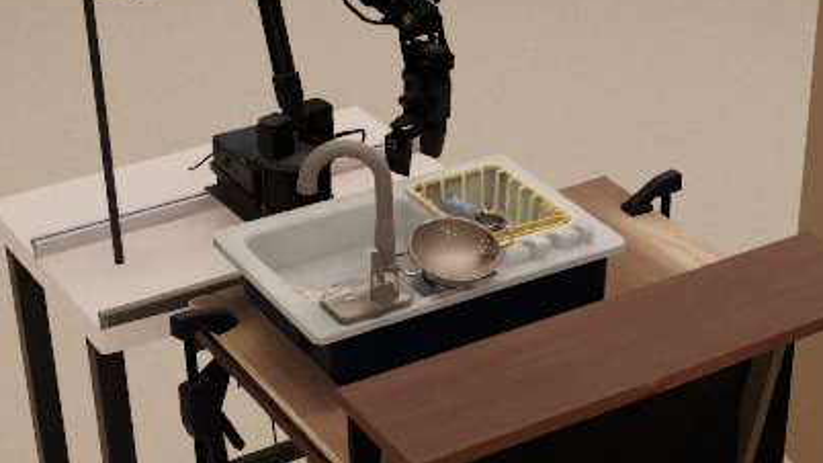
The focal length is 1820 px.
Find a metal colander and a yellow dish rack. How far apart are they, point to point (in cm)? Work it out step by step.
Metal colander: pixel (453, 259), depth ≈ 196.3 cm
Yellow dish rack: pixel (553, 209), depth ≈ 207.4 cm
Offset across the image ≈ 12.7 cm
Depth offset = 207.4 − 196.3 = 11.1 cm
Distance = √(offset across the image² + depth offset²) = √(12.7² + 11.1²) = 16.9 cm
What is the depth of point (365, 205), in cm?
210.4
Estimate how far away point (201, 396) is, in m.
2.021
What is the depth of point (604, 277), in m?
2.027
